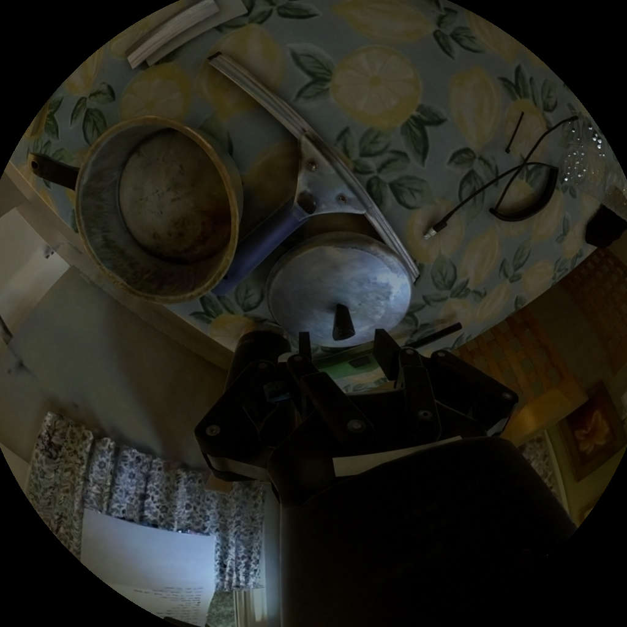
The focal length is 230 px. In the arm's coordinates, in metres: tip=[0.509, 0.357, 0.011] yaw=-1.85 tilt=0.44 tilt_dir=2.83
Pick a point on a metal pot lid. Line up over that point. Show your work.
Metal pot lid: pixel (351, 272)
Spot straight below the gripper: (332, 286)
Offset right in the picture ≈ 0.015 m
Offset up in the picture ≈ 0.017 m
Picture right, in the arm's axes = (cos(yaw), sin(yaw)) = (cos(-1.85), sin(-1.85)) = (-0.276, -0.961)
Picture up, in the arm's axes = (-sin(yaw), cos(yaw)) = (0.961, -0.276)
Move = offset right × picture right + offset up × picture up = 0.015 × (-0.276, -0.961) + 0.017 × (0.961, -0.276) = (0.012, -0.019) m
Goal = tip + move = (0.509, 0.357) + (0.012, -0.019) = (0.521, 0.338) m
Distance to move = √(0.012² + (-0.019)²) = 0.022 m
Lined up to begin with (within 0.02 m)? 0.022 ≥ 0.02, so no
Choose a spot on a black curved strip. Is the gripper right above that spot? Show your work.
Black curved strip: pixel (547, 191)
Spot straight below the gripper: (332, 286)
Offset right in the picture ≈ 0.266 m
Offset up in the picture ≈ 0.139 m
Picture right, in the arm's axes = (cos(yaw), sin(yaw)) = (cos(-1.85), sin(-1.85)) = (-0.276, -0.961)
Picture up, in the arm's axes = (-sin(yaw), cos(yaw)) = (0.961, -0.276)
Move = offset right × picture right + offset up × picture up = 0.266 × (-0.276, -0.961) + 0.139 × (0.961, -0.276) = (0.060, -0.294) m
Goal = tip + move = (0.509, 0.357) + (0.060, -0.294) = (0.569, 0.063) m
Distance to move = √(0.060² + (-0.294)²) = 0.300 m
Lined up (within 0.02 m)? 0.300 ≥ 0.02, so no
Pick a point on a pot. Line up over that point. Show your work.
Pot: pixel (187, 212)
Spot straight below the gripper: (332, 286)
Offset right in the picture ≈ -0.139 m
Offset up in the picture ≈ 0.070 m
Picture right, in the arm's axes = (cos(yaw), sin(yaw)) = (cos(-1.85), sin(-1.85)) = (-0.276, -0.961)
Picture up, in the arm's axes = (-sin(yaw), cos(yaw)) = (0.961, -0.276)
Move = offset right × picture right + offset up × picture up = -0.139 × (-0.276, -0.961) + 0.070 × (0.961, -0.276) = (0.106, 0.114) m
Goal = tip + move = (0.509, 0.357) + (0.106, 0.114) = (0.615, 0.471) m
Distance to move = √(0.106² + 0.114²) = 0.156 m
Lined up to begin with (within 0.02 m)? 0.156 ≥ 0.02, so no
